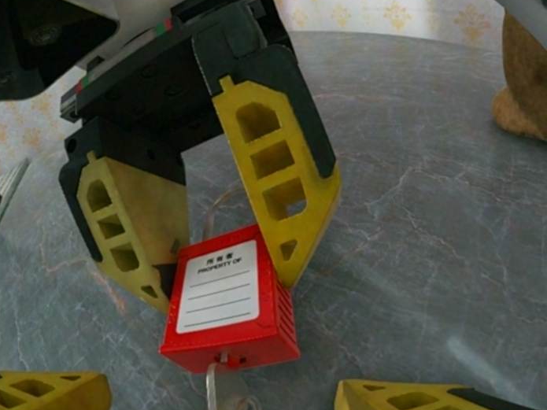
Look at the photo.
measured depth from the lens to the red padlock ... 0.082 m.
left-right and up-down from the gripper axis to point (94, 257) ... Left 0.048 m, up 0.038 m.
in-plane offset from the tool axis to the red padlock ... Left 0.003 m, up 0.029 m.
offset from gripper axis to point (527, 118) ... Right 0.196 m, up 0.109 m.
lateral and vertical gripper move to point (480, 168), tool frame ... Right 0.155 m, up 0.073 m.
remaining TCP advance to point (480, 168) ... 0.073 m.
